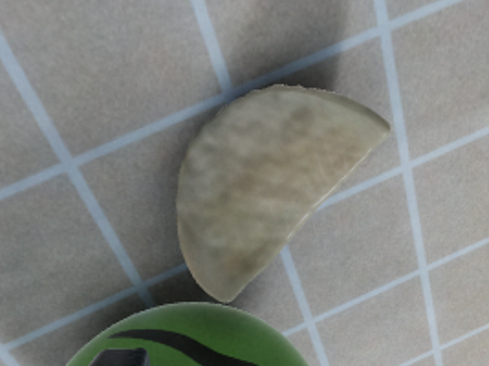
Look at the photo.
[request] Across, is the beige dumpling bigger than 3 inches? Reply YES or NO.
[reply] NO
